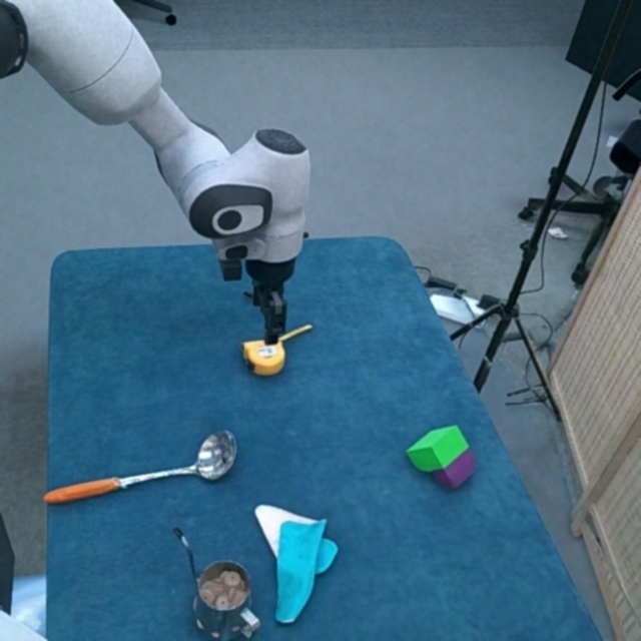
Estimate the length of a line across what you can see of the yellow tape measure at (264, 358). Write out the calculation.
Real size ≈ 6.9 cm
Opposite edges: (244, 358), (284, 358)
Size in pixels = 284 - 244 = 40 px
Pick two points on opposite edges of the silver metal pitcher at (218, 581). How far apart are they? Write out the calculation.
Real size ≈ 6.8 cm
Opposite edges: (197, 587), (248, 574)
Size in pixels = √((248 - 197)² + (587 - 574)²) = 53 px
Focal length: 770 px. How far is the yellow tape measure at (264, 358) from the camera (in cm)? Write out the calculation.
Distance from the camera = focal length · real size / size in pixels = 770 · 6.9 / 40 = 132.8 cm
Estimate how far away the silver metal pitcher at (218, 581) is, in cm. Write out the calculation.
Distance from the camera = focal length · real size / size in pixels = 770 · 6.8 / 53 = 98.8 cm
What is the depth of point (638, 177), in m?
1.91
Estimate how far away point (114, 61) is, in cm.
79.0
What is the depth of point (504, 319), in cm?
198.9
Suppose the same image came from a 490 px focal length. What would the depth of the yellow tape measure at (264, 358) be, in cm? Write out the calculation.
Distance from the camera = focal length · real size / size in pixels = 490 · 6.9 / 40 = 84.5 cm
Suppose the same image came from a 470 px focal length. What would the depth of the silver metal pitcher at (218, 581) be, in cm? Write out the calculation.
Distance from the camera = focal length · real size / size in pixels = 470 · 6.8 / 53 = 60.3 cm
